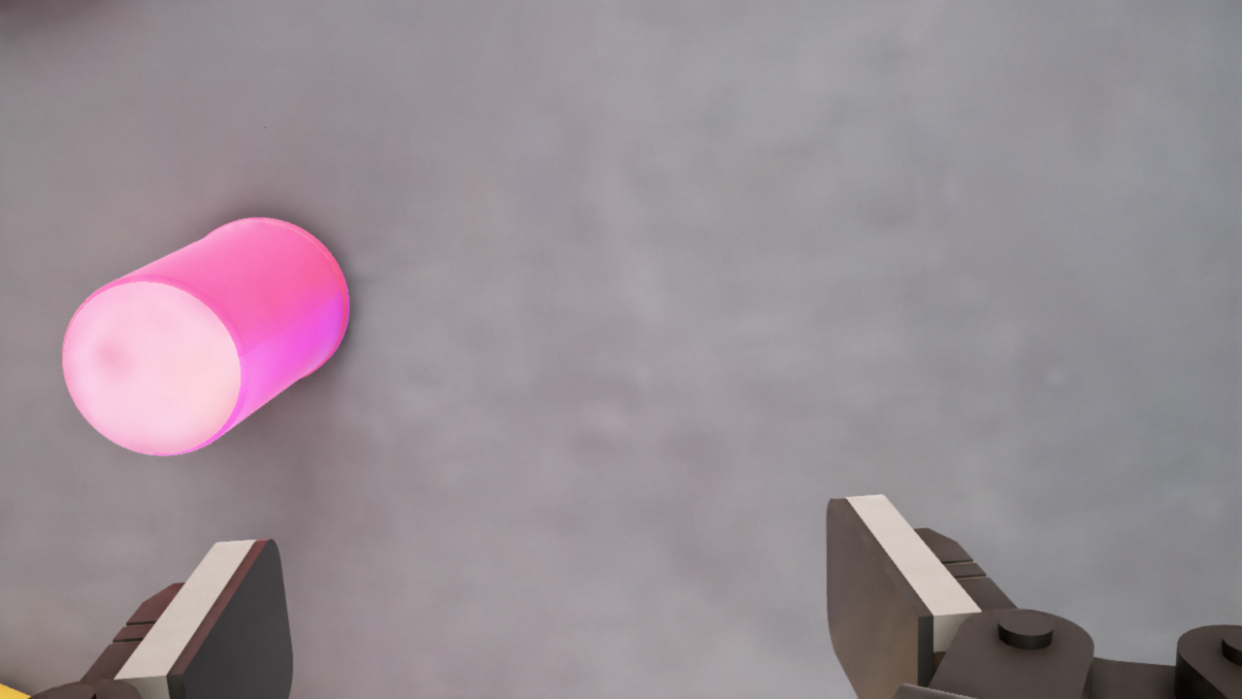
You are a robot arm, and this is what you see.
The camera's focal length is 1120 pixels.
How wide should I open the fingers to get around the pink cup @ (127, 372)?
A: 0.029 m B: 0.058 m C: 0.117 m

A

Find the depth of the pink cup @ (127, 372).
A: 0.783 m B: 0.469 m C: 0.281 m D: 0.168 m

D

